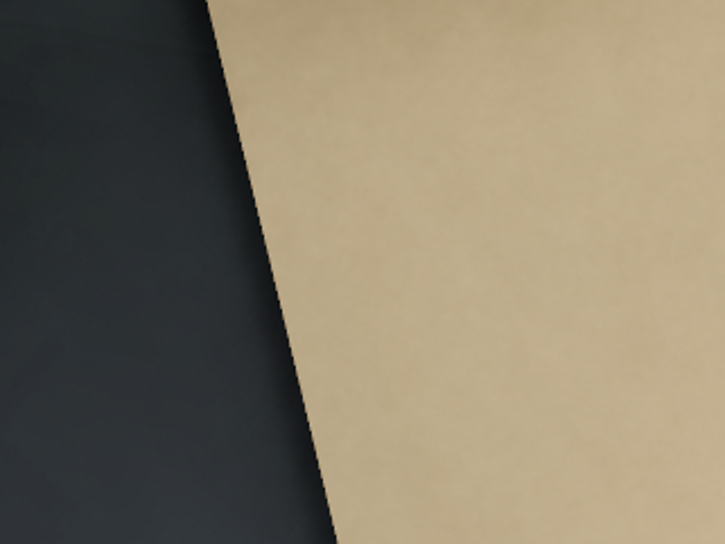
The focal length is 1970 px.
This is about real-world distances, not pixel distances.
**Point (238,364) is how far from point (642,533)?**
about 3.0 inches

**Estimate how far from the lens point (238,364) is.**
about 13.5 inches

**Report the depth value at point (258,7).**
about 14.4 inches

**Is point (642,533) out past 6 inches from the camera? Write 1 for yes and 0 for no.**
1

